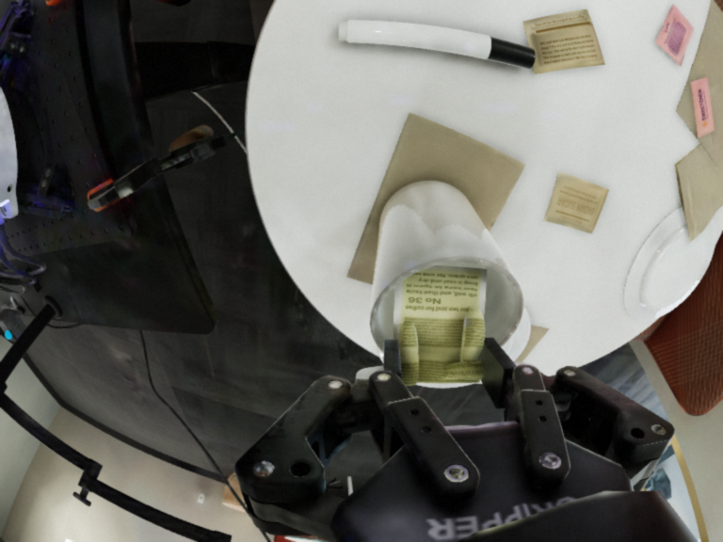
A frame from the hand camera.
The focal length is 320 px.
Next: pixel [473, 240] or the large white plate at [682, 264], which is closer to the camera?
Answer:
pixel [473, 240]
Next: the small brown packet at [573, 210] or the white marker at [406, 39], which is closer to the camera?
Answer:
white marker
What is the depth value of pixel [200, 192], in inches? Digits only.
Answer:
40.5
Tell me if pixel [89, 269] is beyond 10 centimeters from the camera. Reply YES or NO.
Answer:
YES
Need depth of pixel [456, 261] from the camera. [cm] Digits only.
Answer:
14.7
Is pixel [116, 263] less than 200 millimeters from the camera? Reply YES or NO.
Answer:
NO
